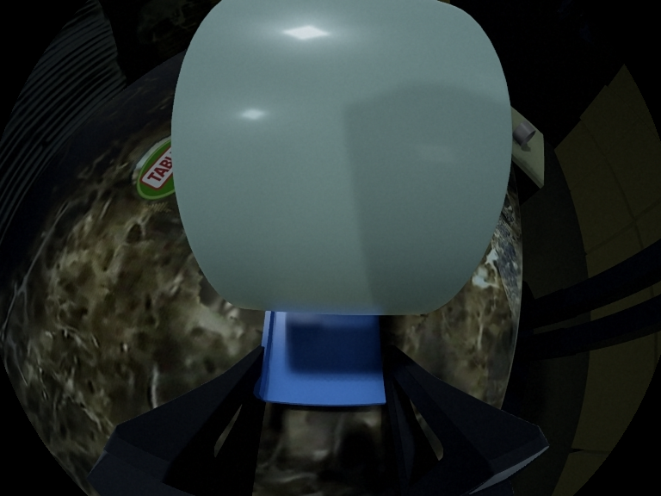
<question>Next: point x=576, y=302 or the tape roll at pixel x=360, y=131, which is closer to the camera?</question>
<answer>The tape roll at pixel x=360, y=131 is nearer the lens.</answer>
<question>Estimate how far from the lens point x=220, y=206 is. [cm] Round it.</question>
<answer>I'd say 3 cm.</answer>
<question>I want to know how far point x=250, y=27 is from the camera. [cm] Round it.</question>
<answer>It's about 2 cm away.</answer>
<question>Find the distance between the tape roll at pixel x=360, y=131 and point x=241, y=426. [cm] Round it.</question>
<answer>About 10 cm apart.</answer>
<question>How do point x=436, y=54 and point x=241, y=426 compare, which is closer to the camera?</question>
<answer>Should be point x=436, y=54.</answer>
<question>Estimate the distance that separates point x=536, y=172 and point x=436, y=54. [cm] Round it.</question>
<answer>It's about 83 cm.</answer>
